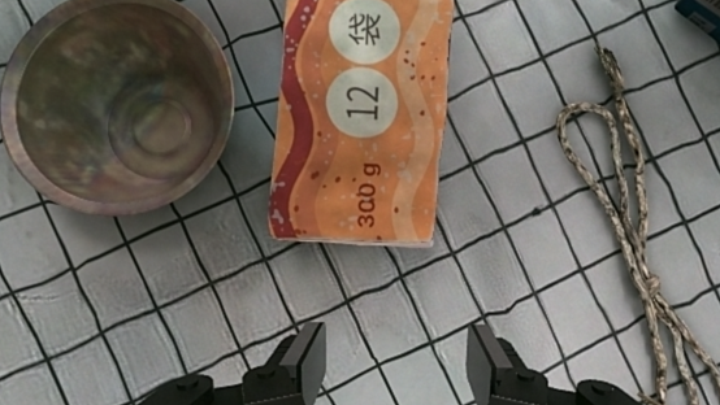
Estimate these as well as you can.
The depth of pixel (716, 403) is 0.228 meters.
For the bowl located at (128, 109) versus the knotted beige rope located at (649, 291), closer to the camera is the knotted beige rope.
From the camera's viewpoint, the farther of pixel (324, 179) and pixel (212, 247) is pixel (212, 247).
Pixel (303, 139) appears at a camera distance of 0.235 meters.
